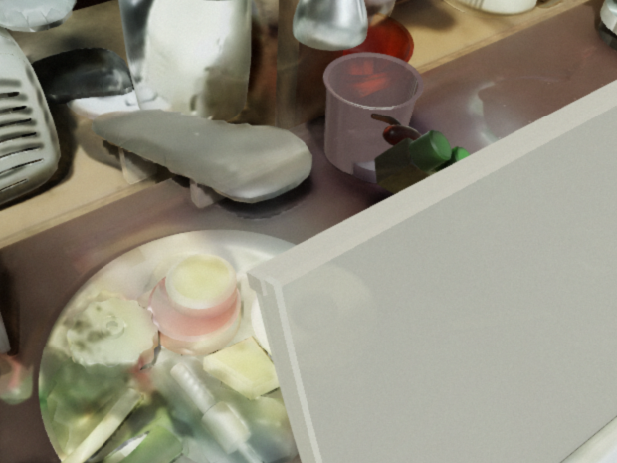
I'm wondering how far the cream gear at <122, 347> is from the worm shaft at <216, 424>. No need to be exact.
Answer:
About 6 cm
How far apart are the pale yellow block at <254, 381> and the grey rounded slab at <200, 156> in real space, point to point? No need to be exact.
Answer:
About 15 cm
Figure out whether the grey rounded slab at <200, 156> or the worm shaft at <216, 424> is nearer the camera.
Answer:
The worm shaft
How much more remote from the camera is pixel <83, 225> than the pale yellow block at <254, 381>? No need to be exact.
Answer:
About 9 cm
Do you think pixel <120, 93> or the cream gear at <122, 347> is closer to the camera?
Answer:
The cream gear at <122, 347>
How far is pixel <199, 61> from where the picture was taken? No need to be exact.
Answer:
About 49 cm
